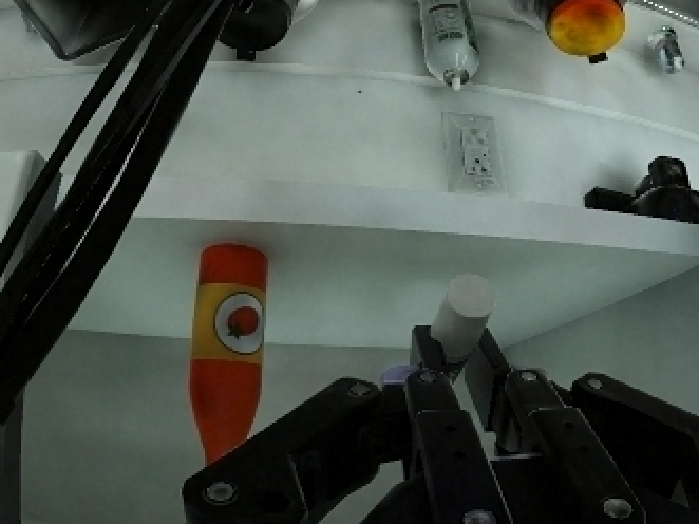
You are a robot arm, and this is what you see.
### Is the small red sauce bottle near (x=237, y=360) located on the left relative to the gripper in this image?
Yes.

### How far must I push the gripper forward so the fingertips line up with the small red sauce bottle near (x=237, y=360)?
Roughly 1.4 cm.

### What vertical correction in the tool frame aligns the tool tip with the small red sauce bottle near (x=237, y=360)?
Down by 1.2 cm.

